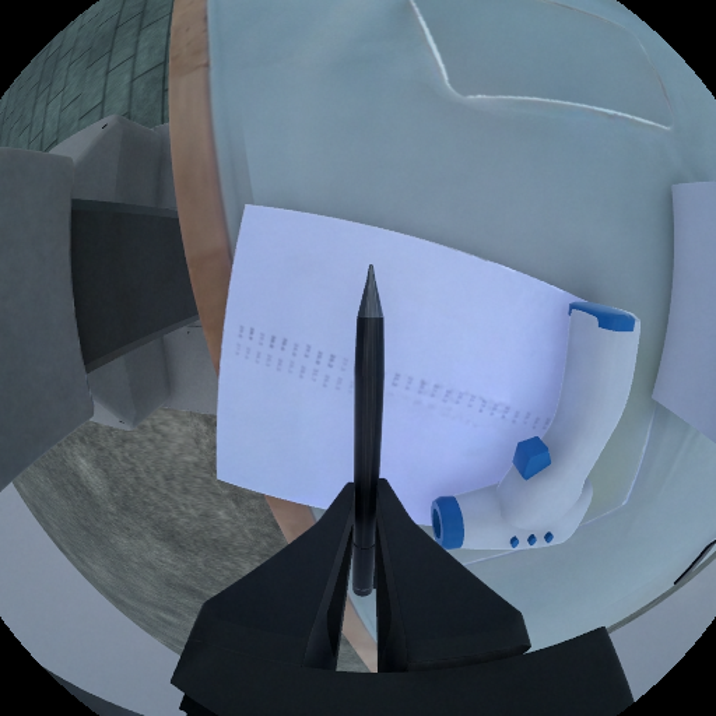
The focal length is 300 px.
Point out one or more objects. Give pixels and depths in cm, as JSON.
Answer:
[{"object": "black pen", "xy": [372, 430], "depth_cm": 8.8}]

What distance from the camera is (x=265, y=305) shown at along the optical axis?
0.13 meters

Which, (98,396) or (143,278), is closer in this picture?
(143,278)

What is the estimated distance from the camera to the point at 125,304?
18.4 centimetres

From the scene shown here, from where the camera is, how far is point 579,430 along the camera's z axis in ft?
0.36

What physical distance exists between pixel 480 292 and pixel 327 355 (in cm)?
7.2

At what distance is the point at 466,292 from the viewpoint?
0.12 metres

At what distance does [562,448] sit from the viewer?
0.12m

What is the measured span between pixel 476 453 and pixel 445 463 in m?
0.02

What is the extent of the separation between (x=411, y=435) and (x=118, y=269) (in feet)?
0.76

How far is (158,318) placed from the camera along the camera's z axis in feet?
0.76

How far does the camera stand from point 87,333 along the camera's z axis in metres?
0.15

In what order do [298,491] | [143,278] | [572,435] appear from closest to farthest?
1. [572,435]
2. [298,491]
3. [143,278]

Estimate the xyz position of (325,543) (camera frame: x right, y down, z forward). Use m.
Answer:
(-0.008, 0.042, 0.061)

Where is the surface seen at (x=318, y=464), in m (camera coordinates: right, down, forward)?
(-0.021, 0.057, 0.154)

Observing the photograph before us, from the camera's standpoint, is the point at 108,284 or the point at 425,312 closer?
the point at 425,312

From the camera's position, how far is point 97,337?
6.17 inches

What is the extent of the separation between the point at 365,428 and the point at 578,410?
0.324 feet
